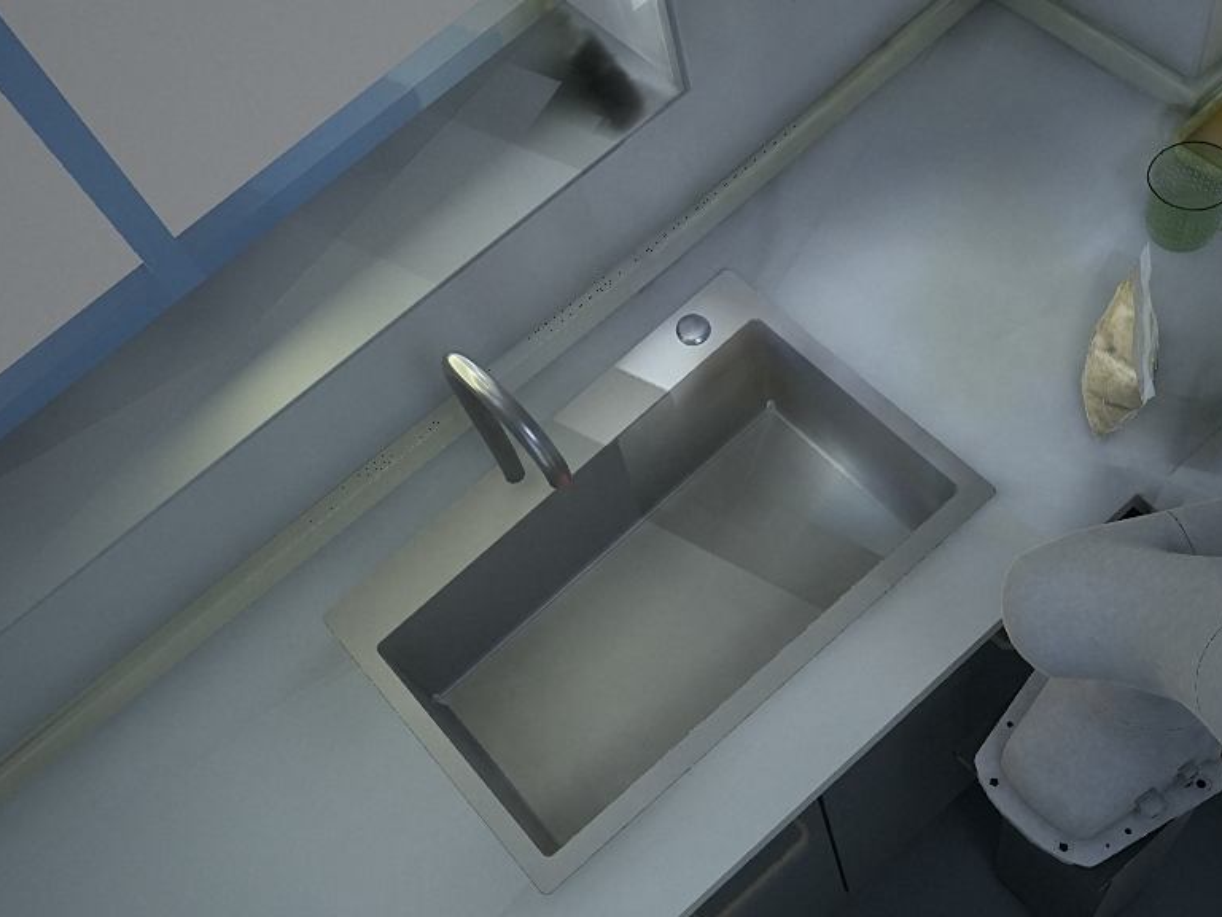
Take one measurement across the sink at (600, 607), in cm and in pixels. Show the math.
Actual size ≈ 60.8 cm
Edge pixels: (433, 758), (858, 375)
Size in the image = √((858 − 433)² + (758 − 375)²) = 572 px
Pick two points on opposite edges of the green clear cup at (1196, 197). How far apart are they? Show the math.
Actual size ≈ 10.4 cm
Edge pixels: (1174, 145), (1213, 237)
Size in the image = √((1213 − 1174)² + (237 − 145)²) = 100 px
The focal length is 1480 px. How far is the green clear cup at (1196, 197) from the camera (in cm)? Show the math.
Distance from the camera = focal length × actual size ÷ size in the image = 1480 × 10.4 ÷ 100 = 153.9 cm
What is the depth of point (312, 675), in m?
1.615
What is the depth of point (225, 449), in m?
1.488
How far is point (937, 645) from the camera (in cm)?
144.6
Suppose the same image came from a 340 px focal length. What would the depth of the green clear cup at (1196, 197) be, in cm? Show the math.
Distance from the camera = focal length × actual size ÷ size in the image = 340 × 10.4 ÷ 100 = 35.4 cm
